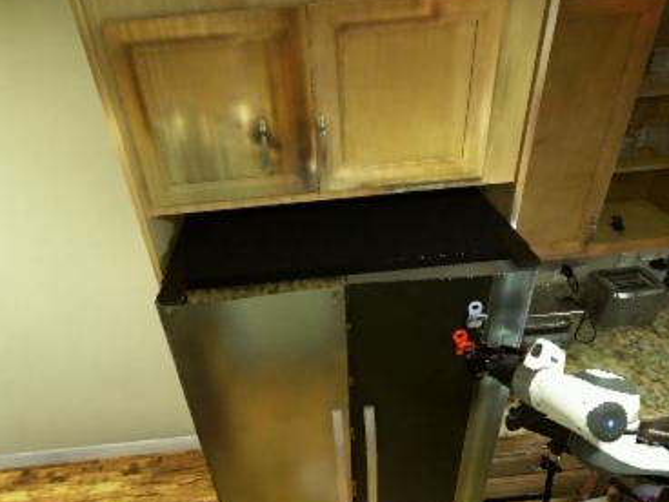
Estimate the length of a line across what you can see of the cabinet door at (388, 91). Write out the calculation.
Real size ≈ 40.9 cm
Endpoints: (313, 98), (495, 82)
Apparent size = √((495 − 313)² + (98 − 82)²) = 183 px
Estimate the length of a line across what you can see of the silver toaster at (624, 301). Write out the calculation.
Real size ≈ 25.2 cm
Endpoints: (621, 267), (627, 325)
Apparent size = √((627 − 621)² + (325 − 267)²) = 58 px
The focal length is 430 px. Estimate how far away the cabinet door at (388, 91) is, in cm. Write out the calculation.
Depth = focal length × real size ÷ apparent size = 430 × 40.9 ÷ 183 = 96.1 cm
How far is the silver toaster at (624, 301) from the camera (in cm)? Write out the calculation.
Depth = focal length × real size ÷ apparent size = 430 × 25.2 ÷ 58 = 186.8 cm
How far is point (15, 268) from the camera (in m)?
1.846
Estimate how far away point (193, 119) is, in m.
0.971
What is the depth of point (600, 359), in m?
1.769
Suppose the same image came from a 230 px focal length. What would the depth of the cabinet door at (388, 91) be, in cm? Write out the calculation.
Depth = focal length × real size ÷ apparent size = 230 × 40.9 ÷ 183 = 51.4 cm
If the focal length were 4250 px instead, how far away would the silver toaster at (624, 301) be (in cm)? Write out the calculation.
Depth = focal length × real size ÷ apparent size = 4250 × 25.2 ÷ 58 = 1846.6 cm
